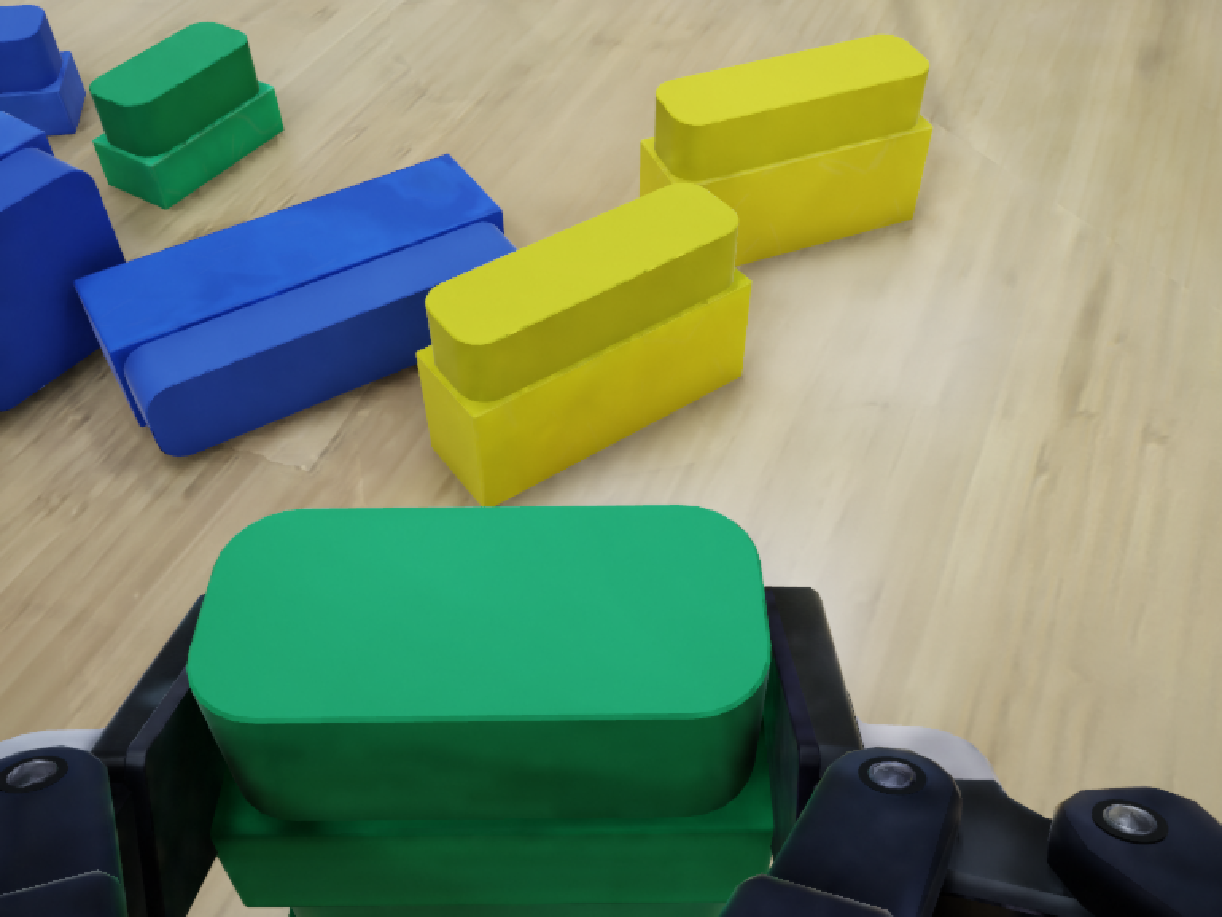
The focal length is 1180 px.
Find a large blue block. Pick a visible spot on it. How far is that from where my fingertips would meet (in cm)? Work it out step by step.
Where the fingertips would meet: pixel (509, 652), depth ≈ 15.4 cm
Large blue block: pixel (360, 266), depth ≈ 36.2 cm
Forward = object depth - fingertip depth = 36.2 - 15.4 = 20.8 cm
Right of the fingertips ≈ -6.3 cm
Down from the fingertips ≈ -8.4 cm
Total distance = √(forward² + right² + down²) = √(20.8² + (-6.3)² + (-8.4)²) = 23.3 cm
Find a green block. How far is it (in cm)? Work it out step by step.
Pixel: (457, 683)
Edges: (200, 709), (763, 703)
Size in pixels = √((763 - 200)² + (709 - 703)²) = 563 px
Real size ≈ 5.5 cm
Distance = focal length × real size / size in pixels = 1180 × 5.5 / 563 = 11.5 cm
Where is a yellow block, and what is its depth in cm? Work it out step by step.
Pixel: (809, 120)
Edges: (639, 186), (930, 122)
Size in pixels = √((930 - 639)² + (186 - 122)²) = 298 px
Real size ≈ 10.0 cm
Distance = focal length × real size / size in pixels = 1180 × 10.0 / 298 = 39.6 cm
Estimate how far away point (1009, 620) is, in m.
0.309
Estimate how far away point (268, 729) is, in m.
0.116
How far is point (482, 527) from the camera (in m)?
0.132
